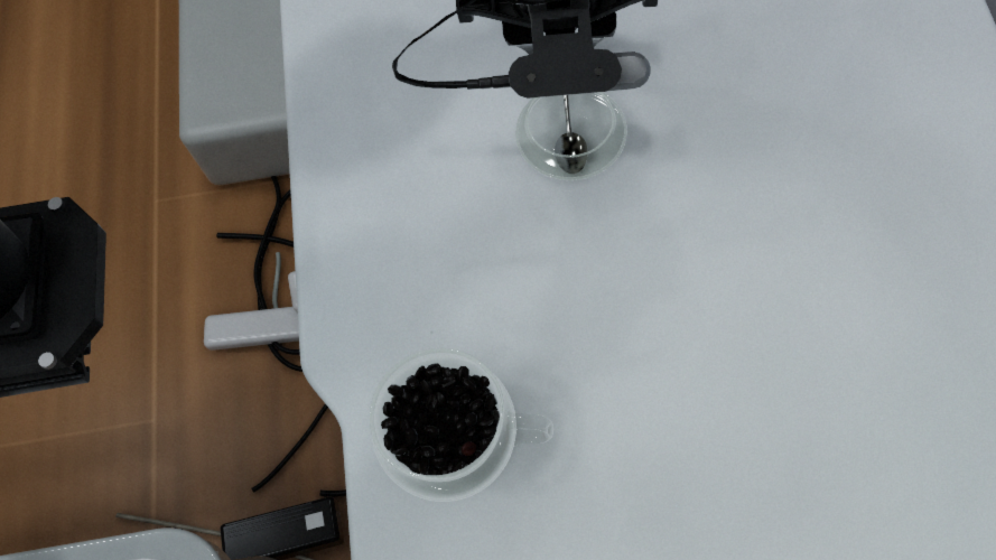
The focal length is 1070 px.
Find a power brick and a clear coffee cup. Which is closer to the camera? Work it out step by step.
Power brick: at (316, 515), depth ~ 144.9 cm
Clear coffee cup: at (461, 485), depth ~ 68.8 cm
Comparison: 68.8 < 144.9
Closer to the camera: clear coffee cup
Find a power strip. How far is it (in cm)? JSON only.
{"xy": [257, 322], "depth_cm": 159.1}
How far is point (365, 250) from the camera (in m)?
0.831
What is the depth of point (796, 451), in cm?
74.5
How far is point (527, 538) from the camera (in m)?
0.728
